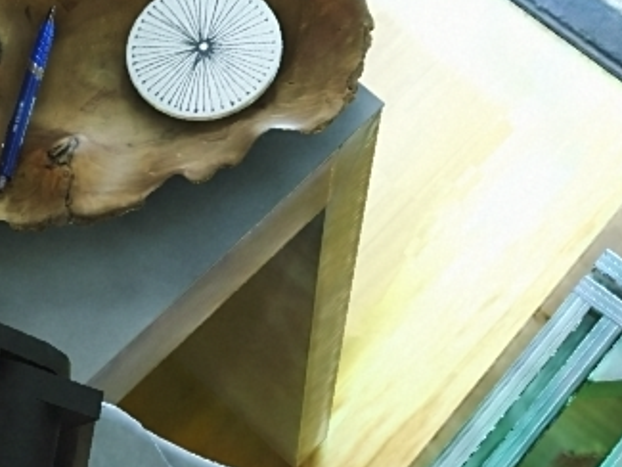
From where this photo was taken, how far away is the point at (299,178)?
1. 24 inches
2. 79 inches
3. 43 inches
3
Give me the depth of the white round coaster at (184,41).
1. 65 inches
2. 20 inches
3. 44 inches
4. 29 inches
3
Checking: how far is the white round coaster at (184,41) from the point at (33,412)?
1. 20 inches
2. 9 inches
1
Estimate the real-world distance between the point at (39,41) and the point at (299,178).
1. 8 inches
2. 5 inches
1
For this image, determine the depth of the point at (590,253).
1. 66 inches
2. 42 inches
2
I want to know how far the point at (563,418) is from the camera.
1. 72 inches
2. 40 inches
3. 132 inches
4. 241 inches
2
